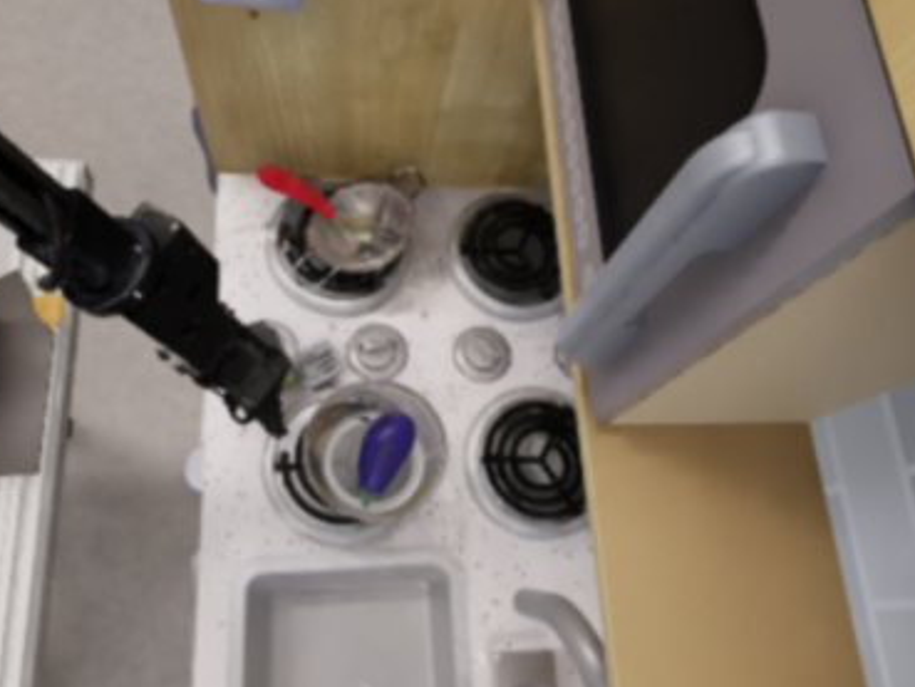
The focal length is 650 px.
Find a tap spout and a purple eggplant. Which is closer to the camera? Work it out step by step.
Tap spout: at (579, 626), depth ≈ 34.5 cm
Purple eggplant: at (383, 450), depth ≈ 49.8 cm
Comparison: 34.5 < 49.8
Closer: tap spout
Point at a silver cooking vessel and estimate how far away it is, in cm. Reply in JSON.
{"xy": [375, 202], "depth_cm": 58.5}
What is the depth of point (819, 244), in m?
0.176
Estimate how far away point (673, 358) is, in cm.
25.2
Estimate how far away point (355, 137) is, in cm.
57.4
